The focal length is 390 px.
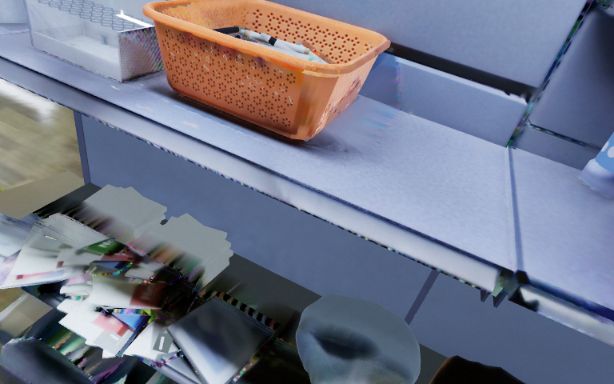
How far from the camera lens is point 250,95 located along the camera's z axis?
17.21 inches

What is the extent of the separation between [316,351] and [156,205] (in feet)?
1.743

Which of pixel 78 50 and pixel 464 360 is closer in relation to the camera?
pixel 78 50

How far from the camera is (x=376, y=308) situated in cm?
69.7

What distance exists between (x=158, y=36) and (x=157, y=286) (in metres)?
0.458

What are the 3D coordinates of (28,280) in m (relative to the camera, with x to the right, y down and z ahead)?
(-0.524, 0.166, 0.727)

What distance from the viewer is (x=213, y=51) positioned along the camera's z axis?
422 mm

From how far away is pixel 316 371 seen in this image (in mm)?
593

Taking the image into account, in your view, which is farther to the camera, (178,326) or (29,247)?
(29,247)

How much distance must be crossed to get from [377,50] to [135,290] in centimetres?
59.4

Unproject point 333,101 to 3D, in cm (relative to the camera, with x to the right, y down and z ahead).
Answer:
(3.1, -10.5, 44.7)

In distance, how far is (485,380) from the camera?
63.1 cm

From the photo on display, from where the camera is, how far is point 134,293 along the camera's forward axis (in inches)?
28.26

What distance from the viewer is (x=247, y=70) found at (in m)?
0.417

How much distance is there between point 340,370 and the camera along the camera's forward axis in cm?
57.6

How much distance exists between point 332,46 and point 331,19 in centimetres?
3.8

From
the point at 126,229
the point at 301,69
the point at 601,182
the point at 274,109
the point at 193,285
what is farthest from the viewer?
the point at 126,229
